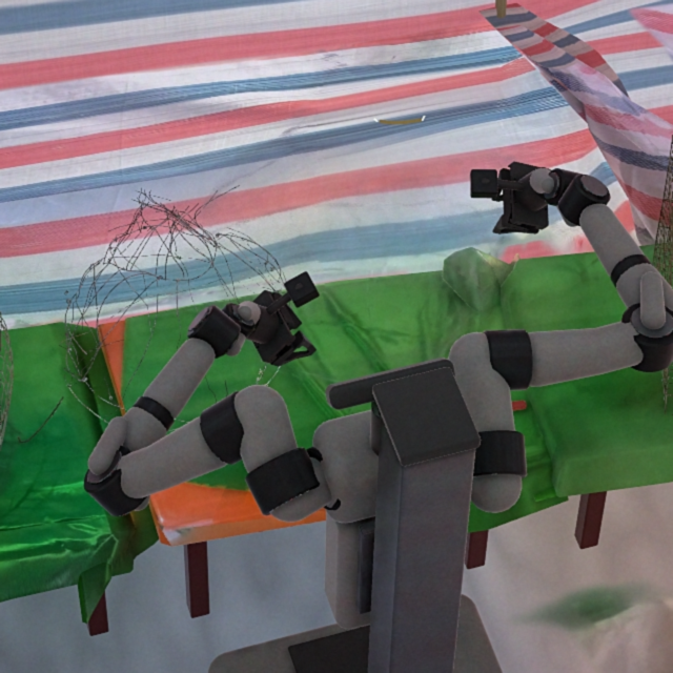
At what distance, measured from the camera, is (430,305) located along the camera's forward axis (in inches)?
185.27

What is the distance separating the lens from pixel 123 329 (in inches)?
183.68

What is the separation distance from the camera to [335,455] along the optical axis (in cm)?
379.1

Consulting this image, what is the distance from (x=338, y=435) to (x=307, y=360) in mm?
829

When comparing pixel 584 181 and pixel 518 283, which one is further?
pixel 518 283

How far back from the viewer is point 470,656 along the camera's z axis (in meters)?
4.507

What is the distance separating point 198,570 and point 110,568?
0.677 feet

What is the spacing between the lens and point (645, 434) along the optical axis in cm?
448.4

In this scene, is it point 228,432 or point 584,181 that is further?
point 584,181

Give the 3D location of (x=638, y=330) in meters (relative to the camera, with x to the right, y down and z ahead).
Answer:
(0.438, -0.008, 3.916)

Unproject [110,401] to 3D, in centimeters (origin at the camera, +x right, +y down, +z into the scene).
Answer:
(-38.6, 11.1, 463.5)

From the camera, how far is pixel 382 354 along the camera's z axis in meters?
4.639

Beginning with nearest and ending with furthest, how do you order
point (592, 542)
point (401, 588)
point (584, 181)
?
1. point (401, 588)
2. point (584, 181)
3. point (592, 542)

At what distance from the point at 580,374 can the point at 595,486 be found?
636 millimetres

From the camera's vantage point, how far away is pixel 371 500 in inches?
150.68

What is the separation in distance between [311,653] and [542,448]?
0.514m

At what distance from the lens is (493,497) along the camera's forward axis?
382.5 cm

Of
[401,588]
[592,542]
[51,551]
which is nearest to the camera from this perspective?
[401,588]

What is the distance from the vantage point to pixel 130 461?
3.899m

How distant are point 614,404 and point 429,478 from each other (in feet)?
3.357

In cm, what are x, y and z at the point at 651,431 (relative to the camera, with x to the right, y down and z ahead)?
(52.2, 15.8, 448.8)

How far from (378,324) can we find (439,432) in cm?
116.8

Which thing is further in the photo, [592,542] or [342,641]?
[592,542]
